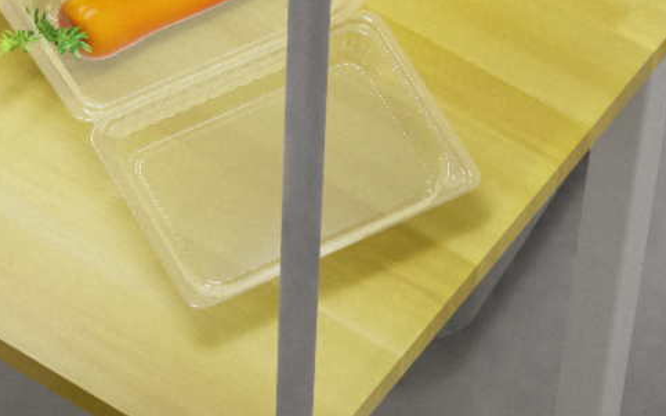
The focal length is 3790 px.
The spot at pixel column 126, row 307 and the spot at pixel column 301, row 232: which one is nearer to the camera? spot at pixel column 301, row 232
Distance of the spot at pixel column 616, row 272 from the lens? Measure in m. 2.83
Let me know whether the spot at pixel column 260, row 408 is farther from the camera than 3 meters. No.
